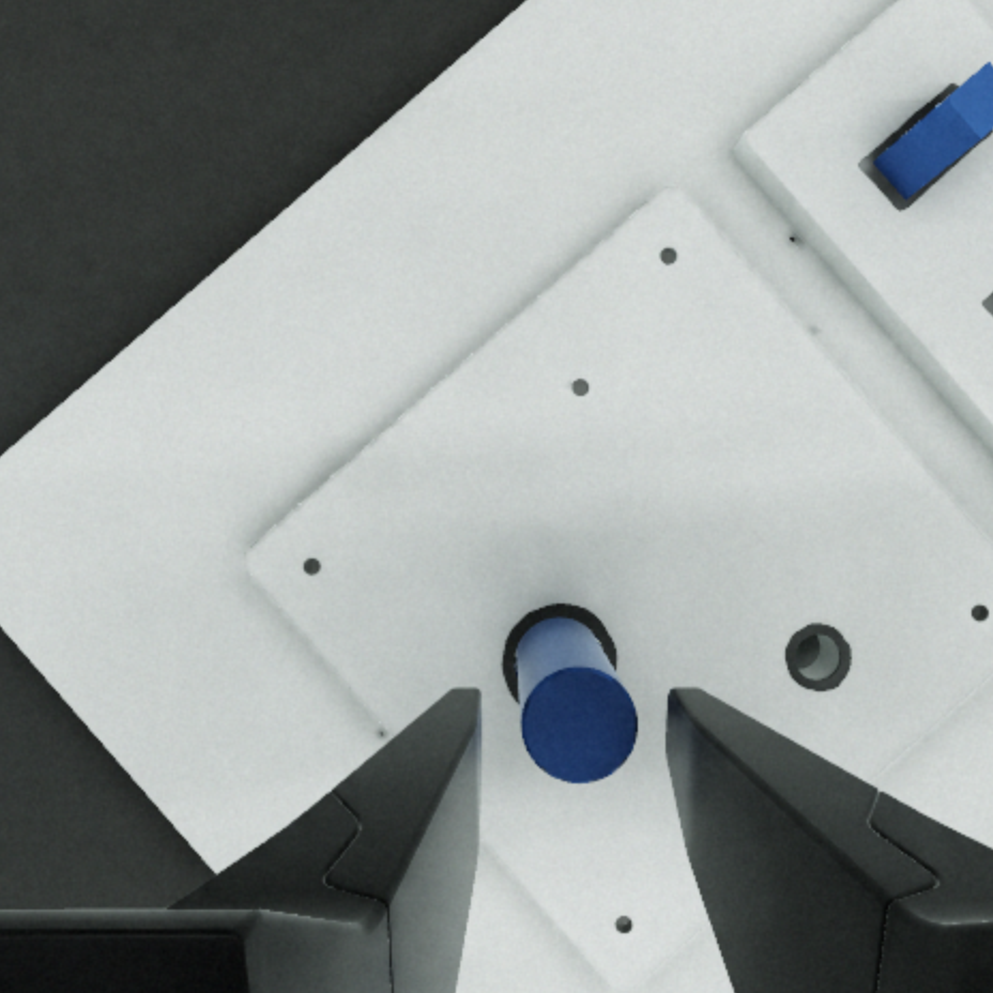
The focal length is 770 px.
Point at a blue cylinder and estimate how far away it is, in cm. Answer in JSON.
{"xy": [570, 675], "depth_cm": 10.5}
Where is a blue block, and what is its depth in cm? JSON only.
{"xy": [932, 138], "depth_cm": 13.5}
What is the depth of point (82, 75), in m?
0.162
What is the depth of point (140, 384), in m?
0.154
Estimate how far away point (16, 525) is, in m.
0.154
